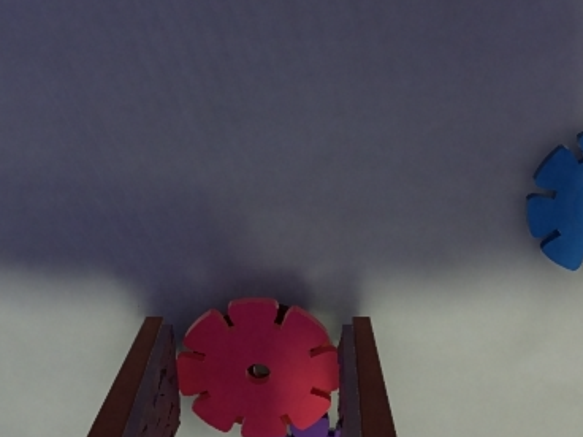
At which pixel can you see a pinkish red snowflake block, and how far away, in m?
[255,409], 0.155 m

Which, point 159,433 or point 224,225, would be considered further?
point 224,225

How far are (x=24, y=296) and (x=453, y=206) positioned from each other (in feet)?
0.312

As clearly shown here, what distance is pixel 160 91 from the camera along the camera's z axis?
14.6 centimetres

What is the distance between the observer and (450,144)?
14.9 cm

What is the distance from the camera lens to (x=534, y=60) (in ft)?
0.465

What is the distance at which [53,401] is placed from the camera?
0.179 m

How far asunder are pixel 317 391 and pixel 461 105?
6.5 cm

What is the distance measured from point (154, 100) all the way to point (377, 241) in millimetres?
55

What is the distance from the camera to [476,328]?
16.8 centimetres

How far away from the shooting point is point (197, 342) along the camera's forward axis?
148 millimetres

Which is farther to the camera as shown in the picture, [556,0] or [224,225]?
[224,225]

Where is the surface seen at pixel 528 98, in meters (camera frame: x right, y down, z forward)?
(0.047, -0.024, 0.145)

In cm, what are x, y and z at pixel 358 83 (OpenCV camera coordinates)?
(1.3, -2.6, 14.4)

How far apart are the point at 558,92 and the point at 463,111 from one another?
0.062ft

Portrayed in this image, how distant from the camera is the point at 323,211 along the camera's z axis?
156 millimetres

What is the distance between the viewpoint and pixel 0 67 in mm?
145
